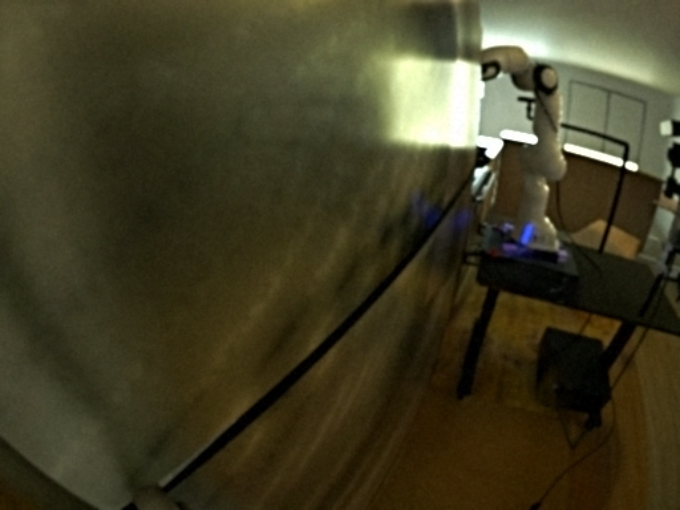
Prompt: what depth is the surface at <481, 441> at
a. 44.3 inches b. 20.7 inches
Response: a. 44.3 inches

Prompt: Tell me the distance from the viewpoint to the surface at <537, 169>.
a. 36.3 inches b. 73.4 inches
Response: a. 36.3 inches

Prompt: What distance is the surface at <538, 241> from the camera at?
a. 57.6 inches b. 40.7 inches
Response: b. 40.7 inches

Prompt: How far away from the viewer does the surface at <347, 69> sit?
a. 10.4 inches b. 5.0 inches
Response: b. 5.0 inches

